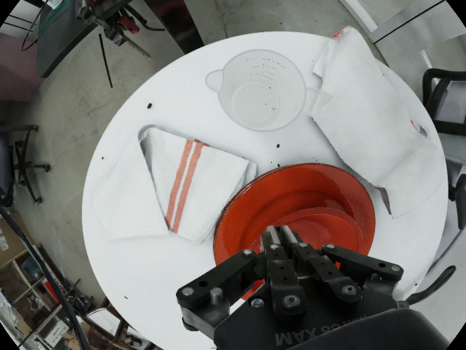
Projected onto the approach axis, the distance from the fingertips to the white towel @ (164, 174) comes to 9.5 cm.
The lateral move that lines the hand up with the white towel @ (164, 174) is 13.7 cm left.
The separation between the fingertips and the measuring jug @ (281, 78) measures 16.9 cm.
The gripper's vertical error to the white towel @ (164, 174), expressed in its own frame, is 4.2 cm up.
